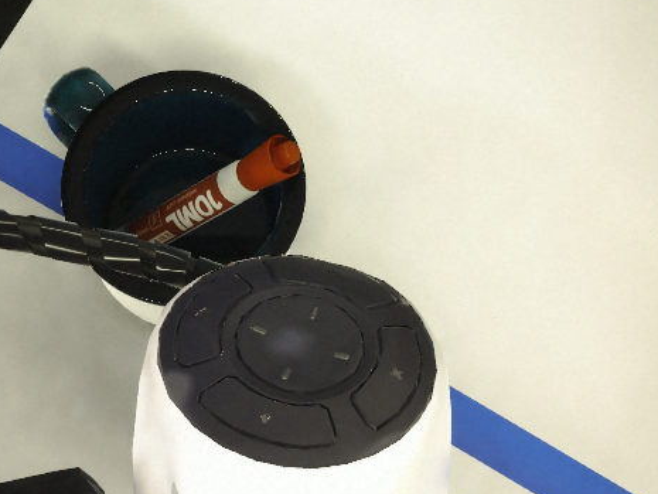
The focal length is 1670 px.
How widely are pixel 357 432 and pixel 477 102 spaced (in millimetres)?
449

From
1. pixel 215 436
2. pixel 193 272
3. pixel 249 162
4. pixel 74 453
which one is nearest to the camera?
pixel 215 436

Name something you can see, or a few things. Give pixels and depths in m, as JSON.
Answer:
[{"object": "marker", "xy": [222, 183], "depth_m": 0.712}]

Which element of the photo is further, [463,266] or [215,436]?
[463,266]

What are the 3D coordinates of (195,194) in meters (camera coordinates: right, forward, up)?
(-0.058, 0.724, 0.023)

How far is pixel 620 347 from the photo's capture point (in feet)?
2.608

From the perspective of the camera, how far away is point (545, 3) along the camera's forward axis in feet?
2.724

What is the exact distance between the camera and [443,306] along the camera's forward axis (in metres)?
0.795

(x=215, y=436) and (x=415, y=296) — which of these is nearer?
(x=215, y=436)

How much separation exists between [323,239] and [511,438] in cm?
13.0

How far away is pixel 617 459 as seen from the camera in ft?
2.570

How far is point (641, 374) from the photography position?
0.793 m

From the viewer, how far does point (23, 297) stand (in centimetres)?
78.6

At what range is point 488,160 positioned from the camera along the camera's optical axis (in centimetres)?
81.2

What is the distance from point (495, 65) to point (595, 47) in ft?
0.167

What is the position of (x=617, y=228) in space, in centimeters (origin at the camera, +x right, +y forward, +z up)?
(14.0, 80.7, 0.9)

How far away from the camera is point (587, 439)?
0.785m

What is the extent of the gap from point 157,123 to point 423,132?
138 millimetres
